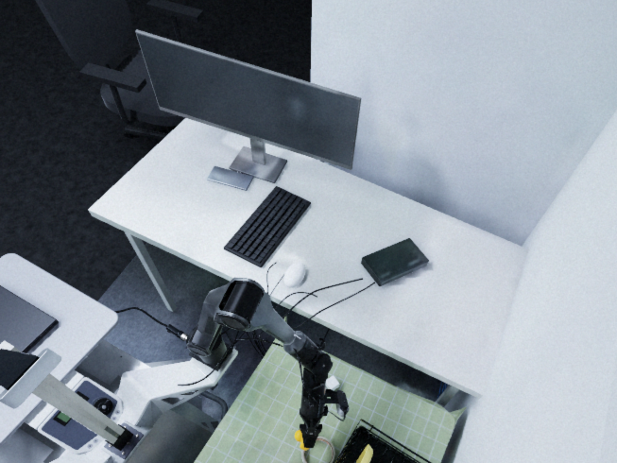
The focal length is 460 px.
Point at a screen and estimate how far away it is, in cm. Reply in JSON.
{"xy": [333, 138], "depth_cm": 147.2}
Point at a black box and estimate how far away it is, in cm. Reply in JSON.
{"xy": [397, 261], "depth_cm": 151.7}
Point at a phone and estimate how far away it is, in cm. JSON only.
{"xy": [215, 173], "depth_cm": 164.9}
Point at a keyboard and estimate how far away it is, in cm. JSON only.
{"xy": [255, 231], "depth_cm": 153.7}
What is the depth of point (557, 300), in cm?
103.4
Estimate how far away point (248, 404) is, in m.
1.322
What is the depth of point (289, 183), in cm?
167.6
